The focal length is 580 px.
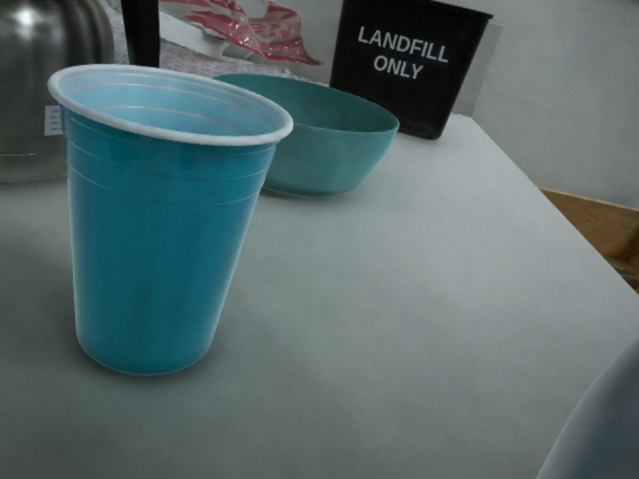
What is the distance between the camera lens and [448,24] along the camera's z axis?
0.70 meters

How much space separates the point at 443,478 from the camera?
0.24 m

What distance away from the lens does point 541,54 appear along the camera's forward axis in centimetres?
95.3

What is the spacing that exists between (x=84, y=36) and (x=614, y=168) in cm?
94.4

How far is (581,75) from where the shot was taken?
3.172ft

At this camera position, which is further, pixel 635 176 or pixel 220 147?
pixel 635 176

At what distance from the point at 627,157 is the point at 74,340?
102.1 cm

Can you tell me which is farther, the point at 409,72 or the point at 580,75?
the point at 580,75

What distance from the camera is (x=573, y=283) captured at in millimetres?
453

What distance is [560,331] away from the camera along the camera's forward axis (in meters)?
0.38

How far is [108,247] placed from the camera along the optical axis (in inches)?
8.53

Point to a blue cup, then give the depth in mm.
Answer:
(193, 194), 206 mm

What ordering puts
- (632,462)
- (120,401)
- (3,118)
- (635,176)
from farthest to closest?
(635,176) > (3,118) > (120,401) > (632,462)

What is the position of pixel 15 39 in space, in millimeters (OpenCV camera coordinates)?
(-182, -119, 340)

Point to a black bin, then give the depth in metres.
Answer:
(403, 45), 0.716 metres

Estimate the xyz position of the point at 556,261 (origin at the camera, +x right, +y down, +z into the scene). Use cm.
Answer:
(19.5, 1.8, 48.5)

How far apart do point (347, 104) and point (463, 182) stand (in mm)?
157

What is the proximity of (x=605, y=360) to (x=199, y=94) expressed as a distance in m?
0.28

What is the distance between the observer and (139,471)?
0.21 meters
